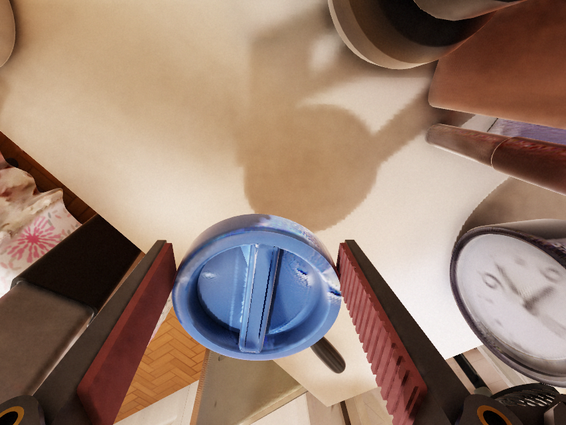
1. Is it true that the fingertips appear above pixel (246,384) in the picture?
yes
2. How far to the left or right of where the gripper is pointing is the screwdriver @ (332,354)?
73 mm to the right
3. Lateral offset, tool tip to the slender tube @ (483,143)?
114 mm to the right
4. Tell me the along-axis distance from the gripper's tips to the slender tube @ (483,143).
roughly 11 mm
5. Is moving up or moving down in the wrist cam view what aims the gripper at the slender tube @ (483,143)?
up
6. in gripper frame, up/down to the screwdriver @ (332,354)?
154 mm down
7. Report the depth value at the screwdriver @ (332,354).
roughly 251 mm
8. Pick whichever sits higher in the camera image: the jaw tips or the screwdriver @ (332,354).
the jaw tips
